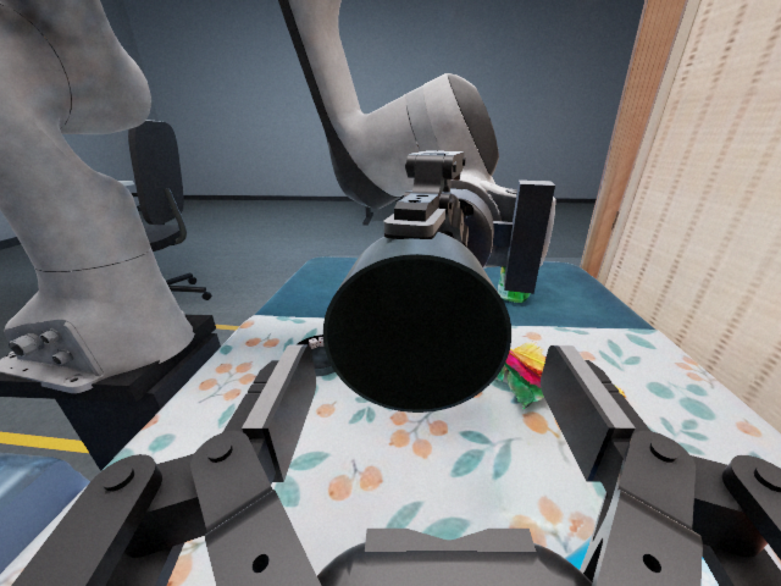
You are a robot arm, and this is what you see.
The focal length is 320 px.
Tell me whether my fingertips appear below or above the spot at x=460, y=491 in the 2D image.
above
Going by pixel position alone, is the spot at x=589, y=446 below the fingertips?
yes
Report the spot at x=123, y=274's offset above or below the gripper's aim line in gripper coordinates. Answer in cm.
down: 8.1
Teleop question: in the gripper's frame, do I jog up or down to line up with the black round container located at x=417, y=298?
down
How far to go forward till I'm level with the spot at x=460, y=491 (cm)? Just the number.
8.1
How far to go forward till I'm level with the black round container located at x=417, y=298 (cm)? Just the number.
7.4
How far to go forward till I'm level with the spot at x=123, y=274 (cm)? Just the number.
25.7
